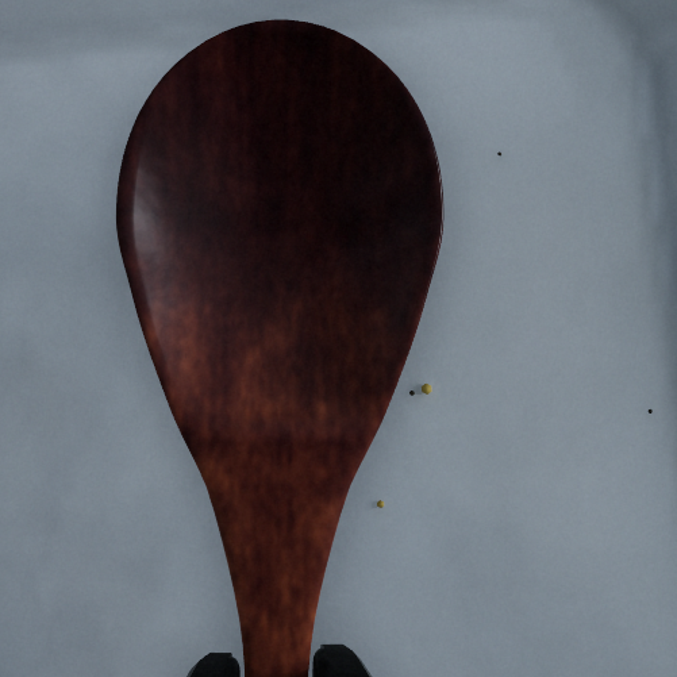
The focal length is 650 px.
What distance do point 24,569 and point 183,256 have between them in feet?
0.249

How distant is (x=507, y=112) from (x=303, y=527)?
3.58 inches

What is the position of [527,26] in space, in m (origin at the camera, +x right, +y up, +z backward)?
(0.037, 0.062, -0.132)

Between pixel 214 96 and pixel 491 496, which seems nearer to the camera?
pixel 214 96

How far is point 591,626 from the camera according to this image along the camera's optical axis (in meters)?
0.131

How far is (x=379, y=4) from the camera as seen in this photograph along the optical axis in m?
0.129

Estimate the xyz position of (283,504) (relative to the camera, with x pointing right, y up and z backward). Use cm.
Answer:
(-0.7, -2.1, -8.4)

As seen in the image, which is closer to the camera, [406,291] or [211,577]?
[406,291]

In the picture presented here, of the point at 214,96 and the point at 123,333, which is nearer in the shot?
the point at 214,96

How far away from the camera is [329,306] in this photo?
9.1 cm

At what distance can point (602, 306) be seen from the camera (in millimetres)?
132

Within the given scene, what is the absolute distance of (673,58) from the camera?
0.429 feet

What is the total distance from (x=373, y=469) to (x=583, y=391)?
0.140ft

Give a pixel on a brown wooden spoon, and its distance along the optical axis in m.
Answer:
(322,237), 0.092 m

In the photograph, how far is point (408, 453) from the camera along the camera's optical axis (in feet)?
0.421

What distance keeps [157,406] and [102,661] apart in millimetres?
49

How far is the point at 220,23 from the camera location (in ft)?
0.413

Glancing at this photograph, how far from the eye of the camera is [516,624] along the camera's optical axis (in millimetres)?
130
